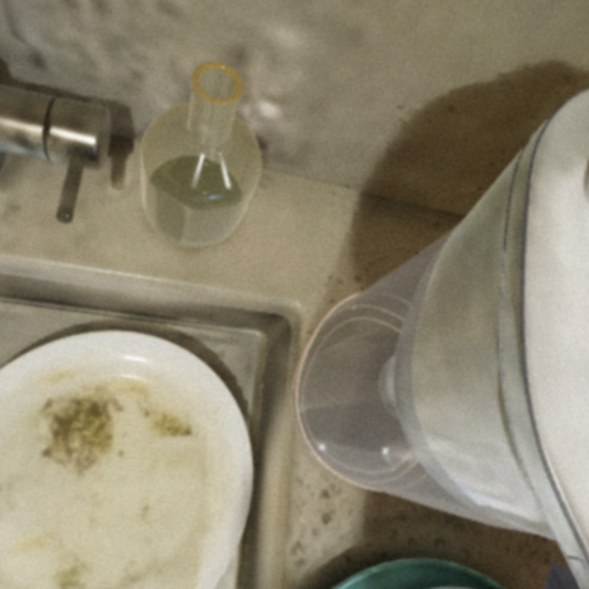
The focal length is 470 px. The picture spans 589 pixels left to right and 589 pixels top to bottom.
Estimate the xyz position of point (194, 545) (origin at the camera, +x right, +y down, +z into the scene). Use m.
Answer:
(-0.089, 0.226, 0.450)

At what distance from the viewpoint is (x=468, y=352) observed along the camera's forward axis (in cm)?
15.1

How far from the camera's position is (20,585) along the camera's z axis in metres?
0.41

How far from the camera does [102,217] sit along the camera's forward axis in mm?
361

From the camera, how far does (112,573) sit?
43.2cm

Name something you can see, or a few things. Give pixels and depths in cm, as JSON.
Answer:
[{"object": "water filter pitcher", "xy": [433, 420], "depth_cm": 17.8}, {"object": "white dish", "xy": [112, 488], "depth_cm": 44.9}, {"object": "clear glass bottle", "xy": [188, 144], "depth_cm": 28.5}]

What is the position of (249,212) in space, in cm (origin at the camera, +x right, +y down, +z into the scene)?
(-3.7, -7.3, 39.7)

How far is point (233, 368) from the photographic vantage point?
1.708 feet

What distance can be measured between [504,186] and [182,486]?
1.360ft

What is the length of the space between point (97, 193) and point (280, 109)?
15.7cm

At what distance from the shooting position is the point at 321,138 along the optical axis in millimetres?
364

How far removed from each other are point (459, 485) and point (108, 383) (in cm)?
37.5

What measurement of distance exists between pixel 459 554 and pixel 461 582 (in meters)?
0.02

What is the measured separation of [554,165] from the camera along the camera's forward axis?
0.481 ft

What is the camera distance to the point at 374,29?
26.2cm

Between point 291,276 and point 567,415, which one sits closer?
point 567,415
